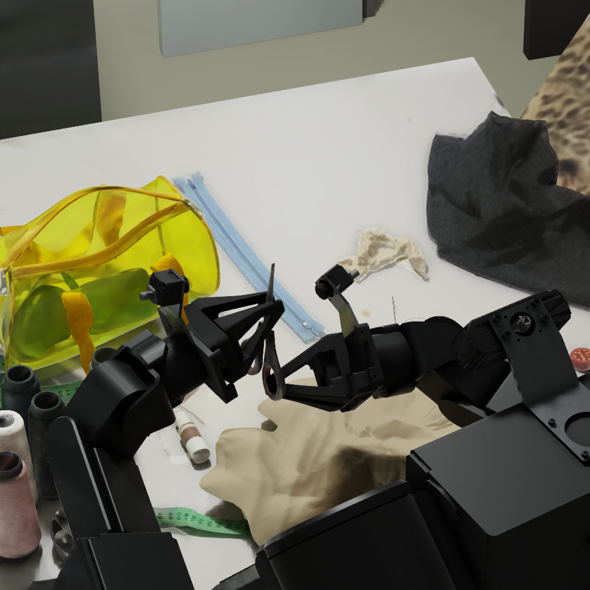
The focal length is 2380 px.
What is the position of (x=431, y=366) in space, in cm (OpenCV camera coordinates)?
(13.5, 7.0, 234.2)

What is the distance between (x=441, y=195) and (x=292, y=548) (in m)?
1.159

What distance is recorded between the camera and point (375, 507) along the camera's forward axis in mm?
1764

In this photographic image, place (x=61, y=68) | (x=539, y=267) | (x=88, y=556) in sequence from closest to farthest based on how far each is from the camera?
1. (x=88, y=556)
2. (x=539, y=267)
3. (x=61, y=68)

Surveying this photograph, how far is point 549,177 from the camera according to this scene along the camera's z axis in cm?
286.0

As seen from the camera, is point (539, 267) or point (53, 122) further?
point (53, 122)

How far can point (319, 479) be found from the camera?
2406mm

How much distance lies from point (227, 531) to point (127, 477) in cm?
24.7

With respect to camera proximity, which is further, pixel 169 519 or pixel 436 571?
pixel 169 519

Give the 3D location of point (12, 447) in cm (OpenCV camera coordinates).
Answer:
(-28.3, 15.3, 238.3)

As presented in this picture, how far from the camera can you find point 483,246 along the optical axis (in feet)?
9.078

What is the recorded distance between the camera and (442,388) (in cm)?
237.1

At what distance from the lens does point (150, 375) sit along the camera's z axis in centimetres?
222.4

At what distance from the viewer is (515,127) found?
292.3cm

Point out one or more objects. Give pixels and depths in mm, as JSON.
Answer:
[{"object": "beige fabric scrap", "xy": [381, 253], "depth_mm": 2770}, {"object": "black cloth", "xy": [536, 239], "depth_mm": 2776}, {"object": "green tape measure", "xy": [173, 518], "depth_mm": 2438}]

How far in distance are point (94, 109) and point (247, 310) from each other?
1.337 m

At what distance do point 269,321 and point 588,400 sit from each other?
502 mm

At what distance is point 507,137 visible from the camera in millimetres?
2904
